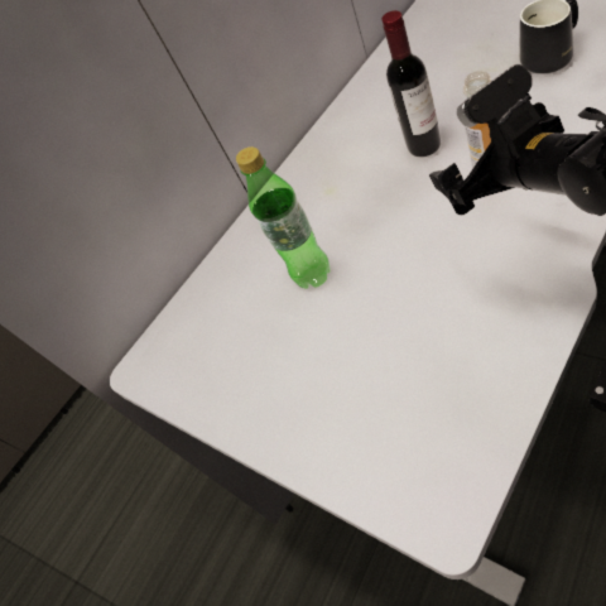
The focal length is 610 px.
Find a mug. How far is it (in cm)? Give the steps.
Location: (552, 37)
Edge pixels: (519, 37), (572, 37)
Apparent size = 572 − 519 = 53 px
Physical size ≈ 9.0 cm
Distance from the camera = focal length × physical size / apparent size = 610 × 9.0 / 53 = 103.6 cm
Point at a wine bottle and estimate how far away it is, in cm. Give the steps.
Location: (403, 62)
Edge pixels: (391, 96), (430, 86)
Apparent size = √((430 − 391)² + (96 − 86)²) = 40 px
Physical size ≈ 6.1 cm
Distance from the camera = focal length × physical size / apparent size = 610 × 6.1 / 40 = 93.0 cm
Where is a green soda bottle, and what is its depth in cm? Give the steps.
Location: (273, 192)
Edge pixels: (265, 235), (306, 214)
Apparent size = √((306 − 265)² + (235 − 214)²) = 46 px
Physical size ≈ 6.2 cm
Distance from the camera = focal length × physical size / apparent size = 610 × 6.2 / 46 = 82.2 cm
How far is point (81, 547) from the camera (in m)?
1.593
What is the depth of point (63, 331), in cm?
83.8
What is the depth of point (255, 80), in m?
1.000
